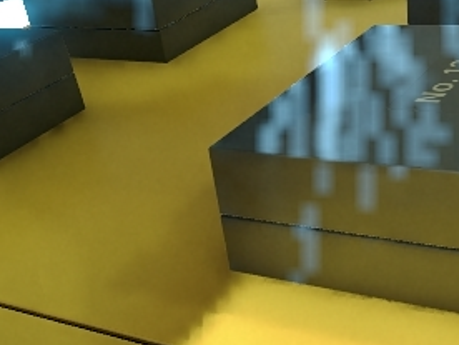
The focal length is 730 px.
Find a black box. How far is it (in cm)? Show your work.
Location: (107, 20)
Endpoints: (26, 12), (257, 3)
Size in pixels = √((257 - 26)² + (12 - 3)²) = 231 px
True size ≈ 15.0 cm
Distance = focal length · true size / size in pixels = 730 · 15.0 / 231 = 47.4 cm
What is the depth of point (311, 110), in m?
0.219
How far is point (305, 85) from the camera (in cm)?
23.9
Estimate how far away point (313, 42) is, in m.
0.424
